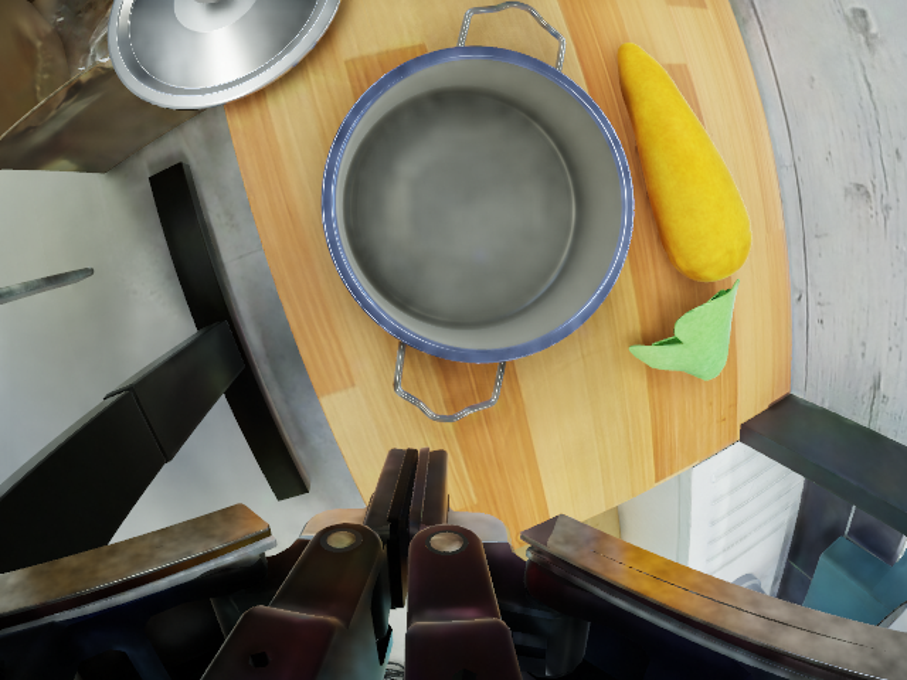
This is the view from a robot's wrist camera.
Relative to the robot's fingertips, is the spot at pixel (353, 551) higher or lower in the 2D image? Lower
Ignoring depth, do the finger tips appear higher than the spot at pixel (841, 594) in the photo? Yes
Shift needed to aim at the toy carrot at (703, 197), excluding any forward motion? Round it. 10 centimeters right, 8 centimeters up
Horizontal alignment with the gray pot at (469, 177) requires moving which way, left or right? Right
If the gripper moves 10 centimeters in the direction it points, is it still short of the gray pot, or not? No
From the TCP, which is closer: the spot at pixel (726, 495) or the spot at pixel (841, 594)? The spot at pixel (726, 495)
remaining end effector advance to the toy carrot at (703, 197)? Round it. 5 centimeters
